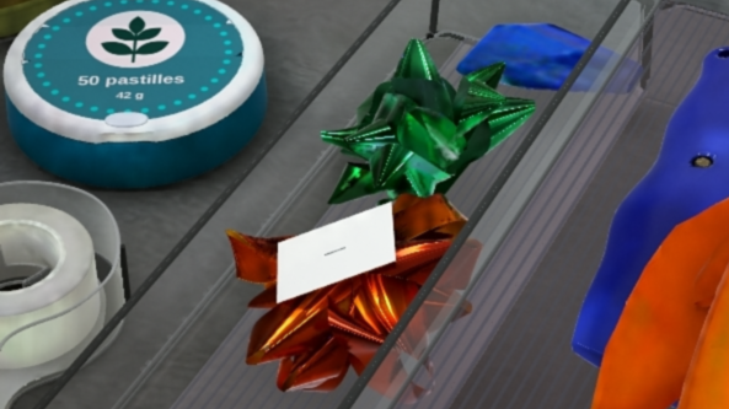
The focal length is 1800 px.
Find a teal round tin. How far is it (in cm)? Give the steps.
Location: (110, 91)
Edge pixels: (6, 98), (265, 75)
Apparent size = sqrt((265 - 6)^2 + (98 - 75)^2) = 260 px
Actual size: about 7.6 cm
Distance = focal length * actual size / apparent size = 1800 * 7.6 / 260 = 52.6 cm
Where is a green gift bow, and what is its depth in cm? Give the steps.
Location: (406, 141)
Edge pixels: (333, 203), (481, 67)
Apparent size = sqrt((481 - 333)^2 + (203 - 67)^2) = 201 px
Actual size: about 5.7 cm
Distance = focal length * actual size / apparent size = 1800 * 5.7 / 201 = 51.0 cm
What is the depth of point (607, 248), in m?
0.440
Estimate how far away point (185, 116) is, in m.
0.523
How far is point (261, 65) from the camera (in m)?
0.547
